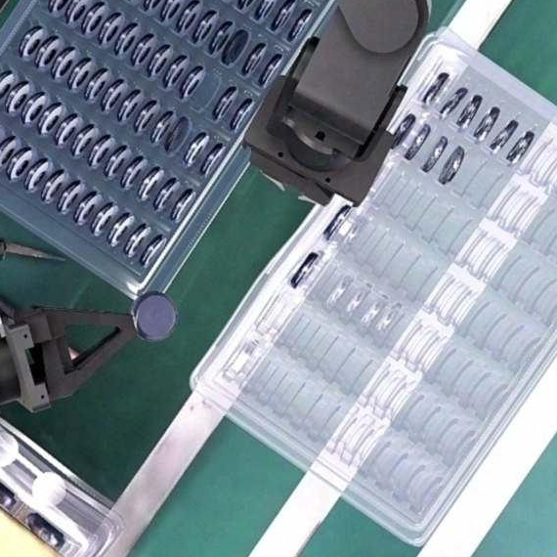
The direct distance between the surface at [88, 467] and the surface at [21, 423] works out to 83 millimetres.
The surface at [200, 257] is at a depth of 1028 millimetres.
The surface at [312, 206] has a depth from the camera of 1026 millimetres.
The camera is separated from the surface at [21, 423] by 1029 millimetres.
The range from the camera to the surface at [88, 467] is 1026 millimetres.
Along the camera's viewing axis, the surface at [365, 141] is 700 millimetres out.
